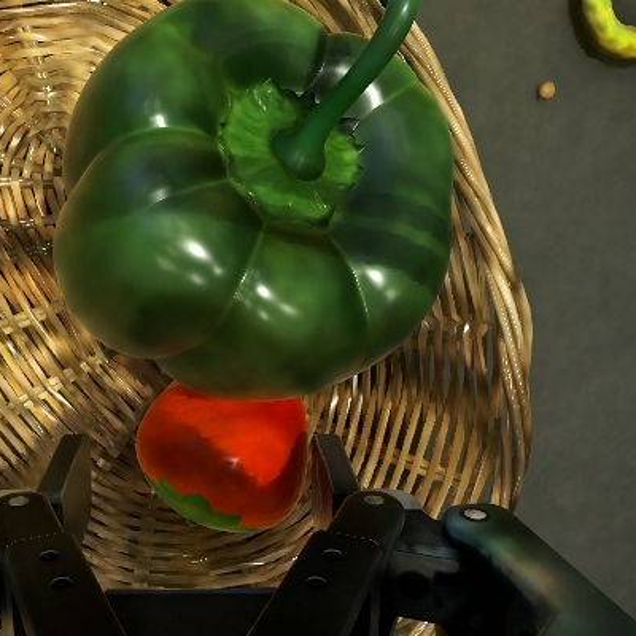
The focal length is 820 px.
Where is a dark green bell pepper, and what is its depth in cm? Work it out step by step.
Location: (315, 215)
Edge pixels: (66, 201), (451, 201)
Apparent size = 451 - 66 = 385 px
True size: about 7.2 cm
Distance from the camera = focal length * true size / apparent size = 820 * 7.2 / 385 = 15.3 cm
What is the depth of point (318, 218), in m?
0.154
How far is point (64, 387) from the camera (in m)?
0.229
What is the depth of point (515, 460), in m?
0.204
